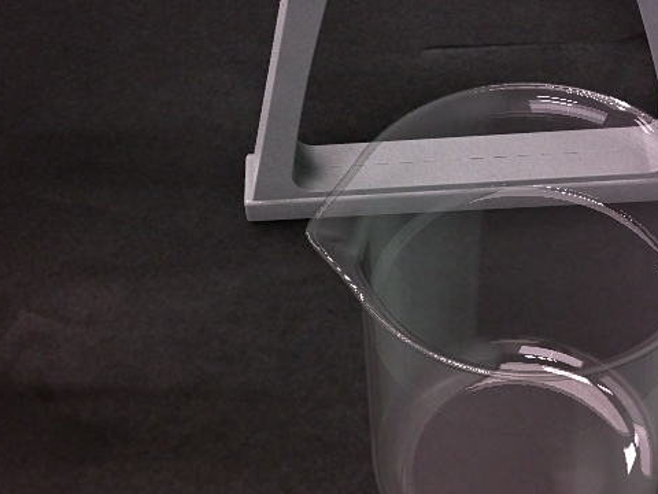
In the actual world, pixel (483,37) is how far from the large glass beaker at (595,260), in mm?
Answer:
about 191 millimetres
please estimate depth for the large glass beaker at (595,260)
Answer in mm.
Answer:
about 419 millimetres
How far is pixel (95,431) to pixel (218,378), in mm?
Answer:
about 42 millimetres
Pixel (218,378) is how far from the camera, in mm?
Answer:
about 502 millimetres
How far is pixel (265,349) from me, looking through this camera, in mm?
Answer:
about 507 millimetres
